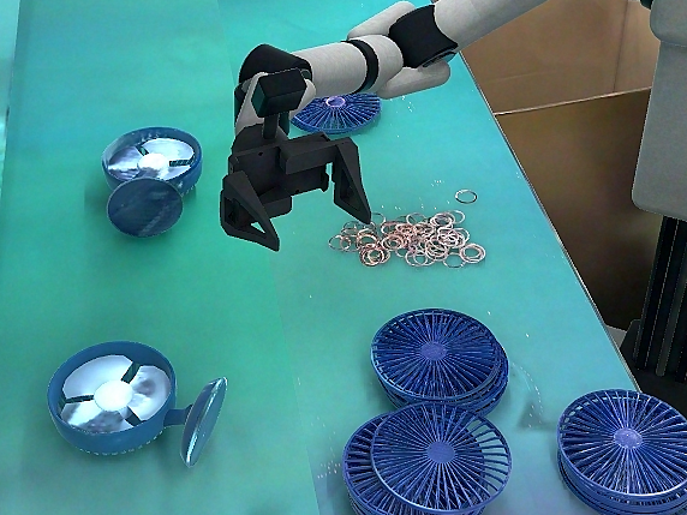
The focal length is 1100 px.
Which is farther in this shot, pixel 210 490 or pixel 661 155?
pixel 661 155

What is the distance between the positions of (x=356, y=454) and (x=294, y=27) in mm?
1025

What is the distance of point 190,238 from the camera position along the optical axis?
151.7cm

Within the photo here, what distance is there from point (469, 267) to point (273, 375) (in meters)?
0.316

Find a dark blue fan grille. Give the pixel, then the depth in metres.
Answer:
(431, 353), 1.272 metres

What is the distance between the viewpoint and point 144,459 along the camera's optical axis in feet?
4.012

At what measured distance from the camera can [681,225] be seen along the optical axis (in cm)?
171.4

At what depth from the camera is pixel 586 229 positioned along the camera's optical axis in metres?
2.105

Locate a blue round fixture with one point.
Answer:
(99, 367)

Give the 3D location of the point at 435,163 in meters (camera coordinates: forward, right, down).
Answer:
(1.641, 0.137, -0.140)

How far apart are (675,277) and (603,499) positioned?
0.731m

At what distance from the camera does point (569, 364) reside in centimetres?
132.5

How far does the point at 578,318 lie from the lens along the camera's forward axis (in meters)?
1.385

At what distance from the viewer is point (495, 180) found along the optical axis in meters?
1.607

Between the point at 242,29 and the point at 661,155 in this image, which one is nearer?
the point at 661,155

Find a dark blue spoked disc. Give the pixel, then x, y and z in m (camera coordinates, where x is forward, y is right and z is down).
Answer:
(629, 436), at (1.177, 0.303, 0.189)

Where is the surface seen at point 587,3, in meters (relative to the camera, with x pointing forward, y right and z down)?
(2.358, 0.522, -0.545)

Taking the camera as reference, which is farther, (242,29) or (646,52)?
(646,52)

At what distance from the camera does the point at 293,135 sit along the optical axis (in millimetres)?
1706

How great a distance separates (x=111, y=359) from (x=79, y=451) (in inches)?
4.49
